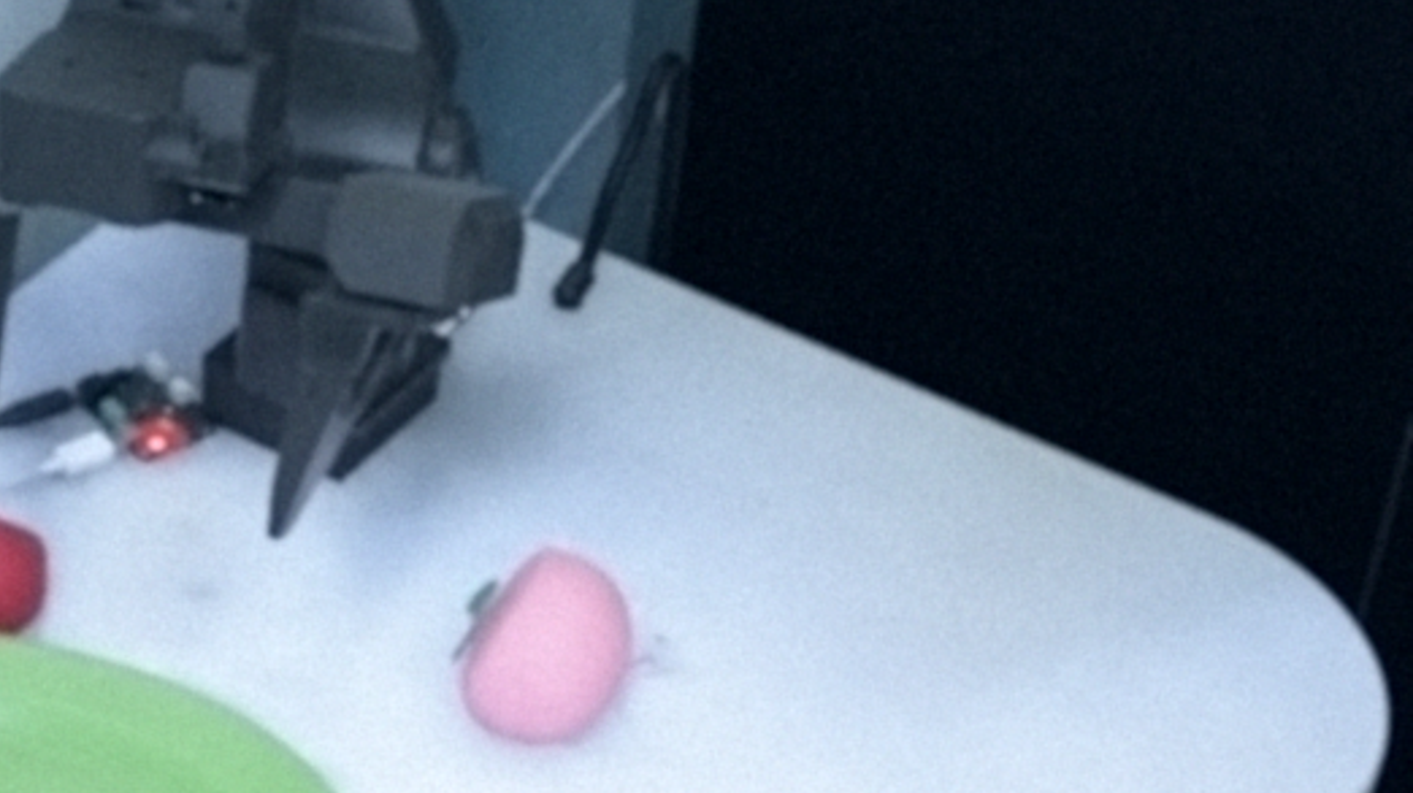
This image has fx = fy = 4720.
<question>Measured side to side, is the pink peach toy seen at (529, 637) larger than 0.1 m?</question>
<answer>No</answer>
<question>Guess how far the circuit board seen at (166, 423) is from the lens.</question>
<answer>1.60 m</answer>
